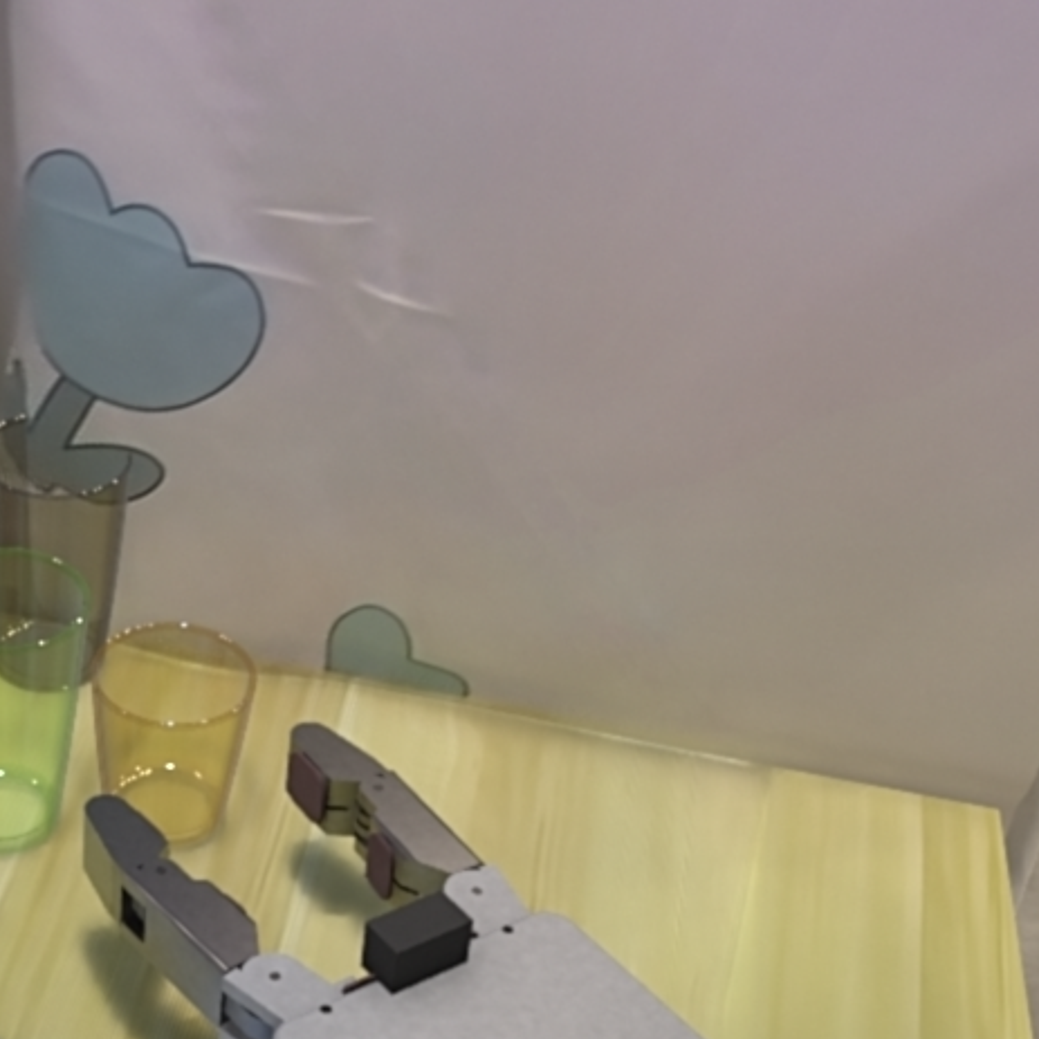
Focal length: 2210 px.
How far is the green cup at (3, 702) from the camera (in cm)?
110.1
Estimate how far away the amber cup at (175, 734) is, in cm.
109.8
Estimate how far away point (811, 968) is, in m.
1.086
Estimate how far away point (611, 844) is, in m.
1.149
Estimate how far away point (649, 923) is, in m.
1.102
